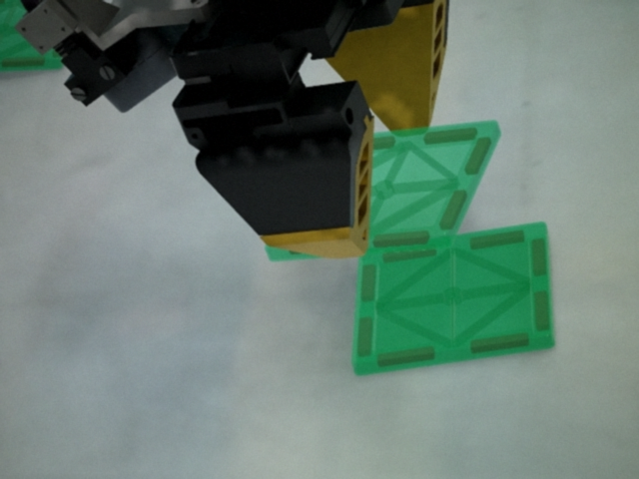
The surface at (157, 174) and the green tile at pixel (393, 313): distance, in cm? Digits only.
18.1
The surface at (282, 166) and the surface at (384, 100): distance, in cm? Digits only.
11.1
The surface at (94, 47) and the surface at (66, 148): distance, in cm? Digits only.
19.5
